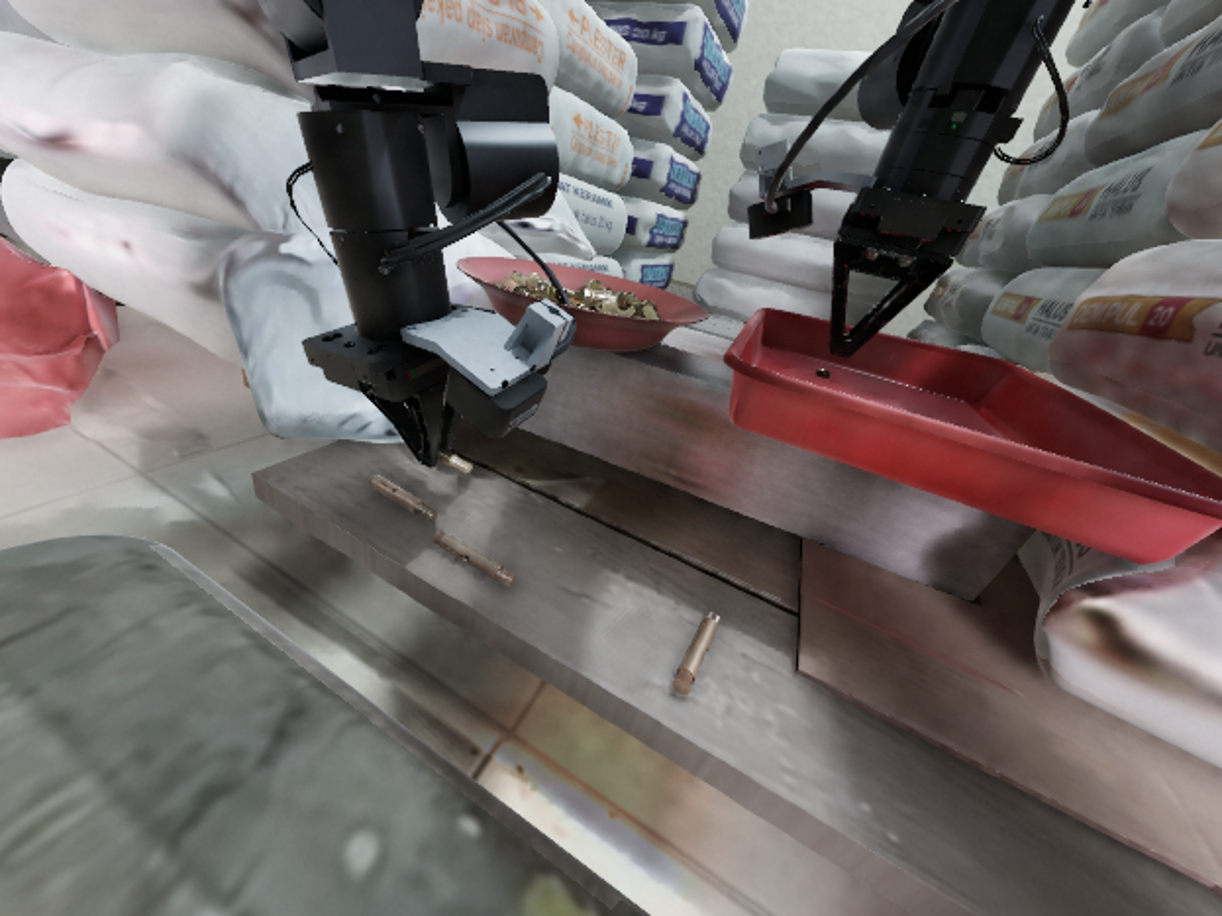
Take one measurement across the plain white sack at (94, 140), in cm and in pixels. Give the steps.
Actual size ≈ 13.2 cm
Endpoints: (83, 192), (113, 57)
Apparent size = √((113 - 83)² + (192 - 57)²) = 138 px
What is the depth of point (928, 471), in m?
0.239
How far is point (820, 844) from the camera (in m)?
0.195
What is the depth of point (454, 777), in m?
0.093
